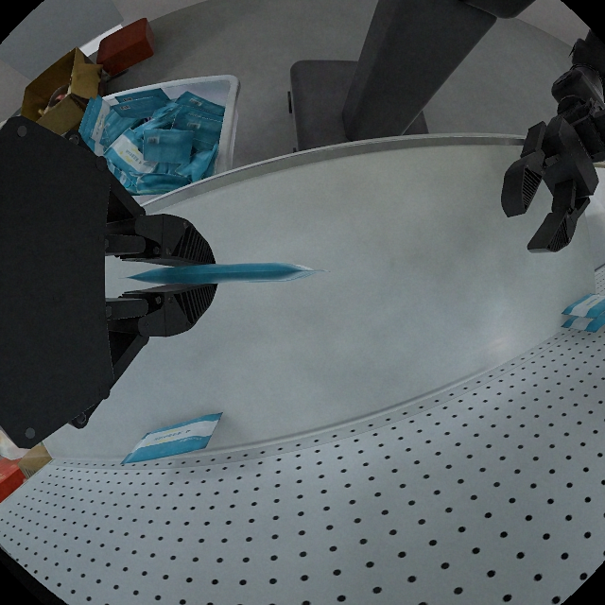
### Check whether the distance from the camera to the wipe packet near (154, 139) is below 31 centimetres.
nope

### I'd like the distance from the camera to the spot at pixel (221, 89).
47.5 centimetres

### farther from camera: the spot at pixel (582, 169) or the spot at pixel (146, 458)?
the spot at pixel (146, 458)

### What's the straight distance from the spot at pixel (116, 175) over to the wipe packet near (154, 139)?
13.8 centimetres

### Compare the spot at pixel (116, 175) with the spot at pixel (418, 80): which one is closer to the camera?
the spot at pixel (418, 80)

